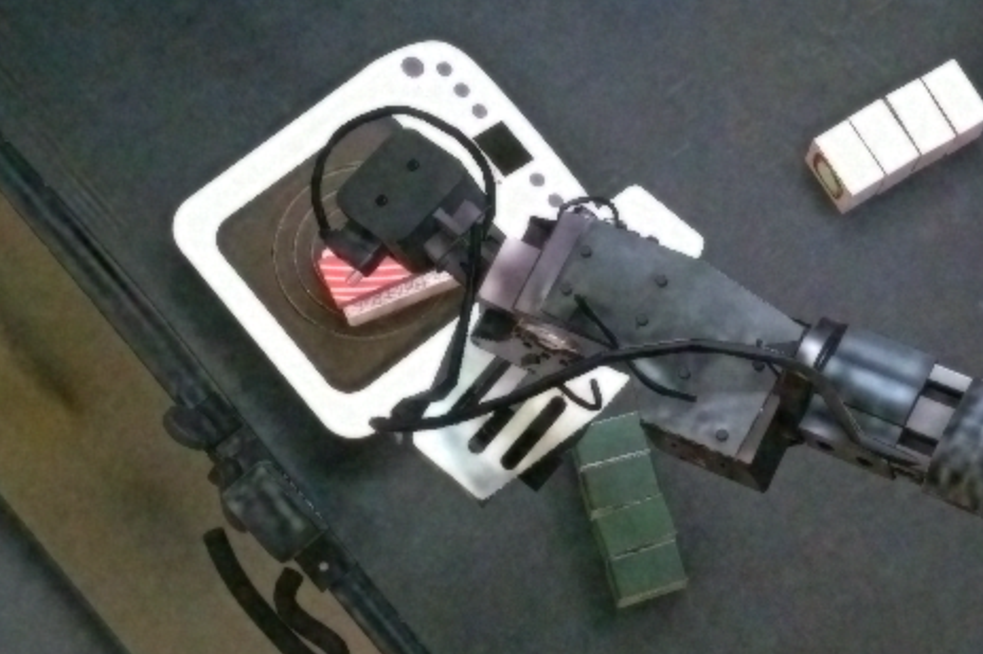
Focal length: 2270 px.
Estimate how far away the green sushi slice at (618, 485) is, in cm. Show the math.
Physical size ≈ 3.9 cm
Opposite edges: (582, 496), (657, 474)
Size in pixels = sqrt((657 - 582)^2 + (496 - 474)^2) = 78 px
Distance from the camera = focal length * physical size / size in pixels = 2270 * 3.9 / 78 = 113.5 cm
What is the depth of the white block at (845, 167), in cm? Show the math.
Physical size ≈ 4.3 cm
Opposite edges: (822, 133), (866, 199)
Size in pixels = sqrt((866 - 822)^2 + (199 - 133)^2) = 79 px
Distance from the camera = focal length * physical size / size in pixels = 2270 * 4.3 / 79 = 123.6 cm
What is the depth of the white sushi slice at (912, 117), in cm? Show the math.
Physical size ≈ 4.3 cm
Opposite edges: (897, 89), (936, 159)
Size in pixels = sqrt((936 - 897)^2 + (159 - 89)^2) = 80 px
Distance from the camera = focal length * physical size / size in pixels = 2270 * 4.3 / 80 = 122.0 cm
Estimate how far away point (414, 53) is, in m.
1.18
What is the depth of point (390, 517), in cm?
116.3
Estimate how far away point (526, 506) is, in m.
1.17
